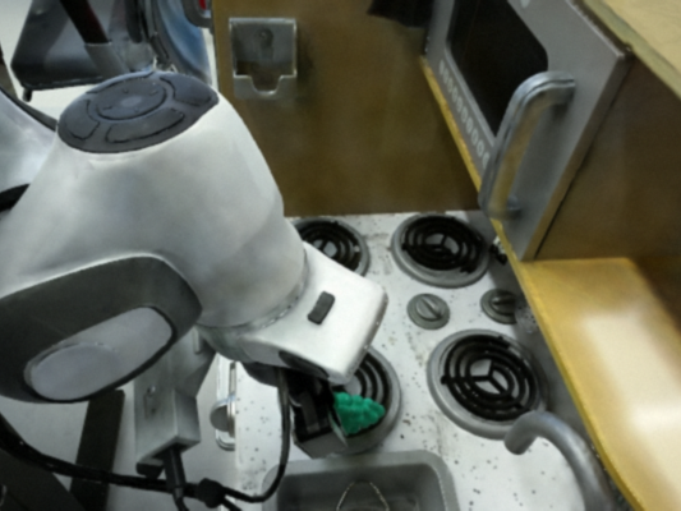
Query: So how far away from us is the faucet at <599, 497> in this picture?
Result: About 0.350 metres
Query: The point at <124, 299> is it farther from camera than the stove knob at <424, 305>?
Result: No
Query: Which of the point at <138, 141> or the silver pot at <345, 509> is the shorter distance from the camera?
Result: The point at <138, 141>
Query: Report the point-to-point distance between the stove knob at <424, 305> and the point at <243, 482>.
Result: About 0.292 metres
